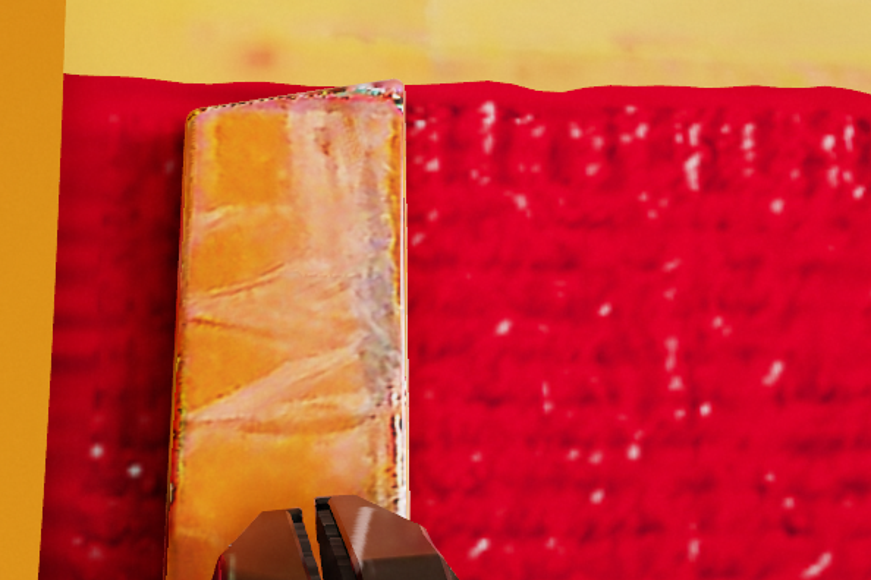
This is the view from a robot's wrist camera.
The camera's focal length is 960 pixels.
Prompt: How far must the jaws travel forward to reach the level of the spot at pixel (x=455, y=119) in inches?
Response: I'd say 1.6 inches.

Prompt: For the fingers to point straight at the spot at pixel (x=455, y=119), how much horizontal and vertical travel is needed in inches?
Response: Roughly 0.9 inches right and 1.4 inches up.

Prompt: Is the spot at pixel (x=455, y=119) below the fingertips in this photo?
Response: No.

